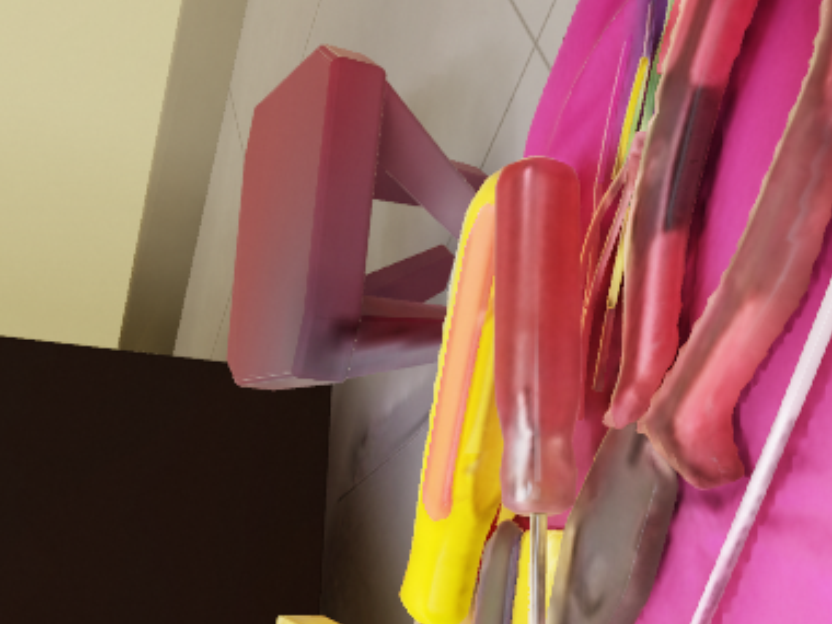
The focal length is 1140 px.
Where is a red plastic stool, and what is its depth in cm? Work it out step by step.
Pixel: (290, 182)
Edge pixels: (346, 378), (375, 63)
Span in pixels = √((375 − 346)² + (378 − 63)²) = 316 px
Physical span ≈ 24.0 cm
Distance from the camera = focal length × physical span ÷ span in pixels = 1140 × 24.0 ÷ 316 = 86.6 cm
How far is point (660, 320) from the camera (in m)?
0.225
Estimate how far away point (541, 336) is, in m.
0.231
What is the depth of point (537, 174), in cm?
23.8
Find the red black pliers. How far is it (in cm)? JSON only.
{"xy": [811, 152], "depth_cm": 19.1}
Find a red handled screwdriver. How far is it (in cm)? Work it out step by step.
Pixel: (541, 362)
Edge pixels: (499, 481), (575, 481)
Span in pixels = 575 − 499 = 76 px
Physical span ≈ 1.5 cm
Distance from the camera = focal length × physical span ÷ span in pixels = 1140 × 1.5 ÷ 76 = 22.5 cm
